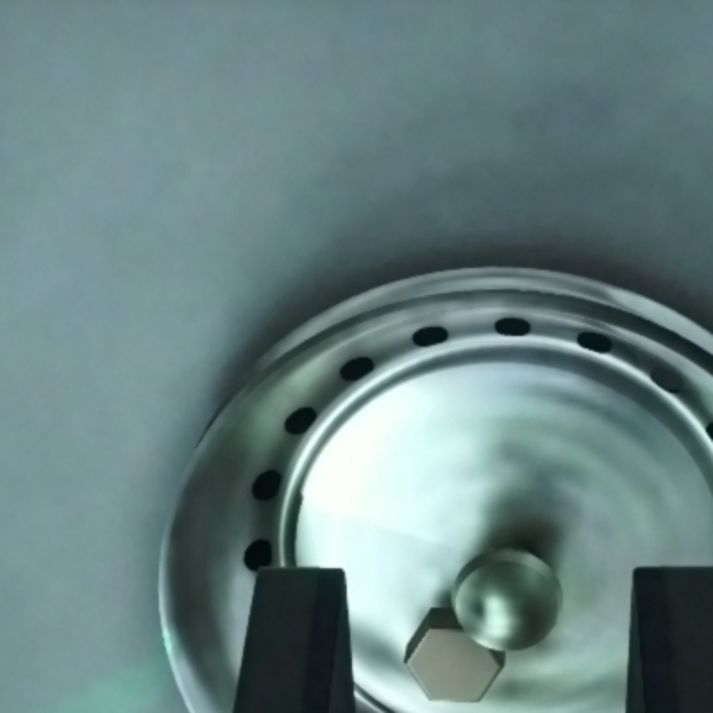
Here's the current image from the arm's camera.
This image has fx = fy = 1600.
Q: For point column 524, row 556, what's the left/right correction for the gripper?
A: right 0.3 cm
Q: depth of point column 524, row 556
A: 18.1 cm
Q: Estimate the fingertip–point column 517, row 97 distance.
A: 7.3 cm
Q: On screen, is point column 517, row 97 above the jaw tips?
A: yes
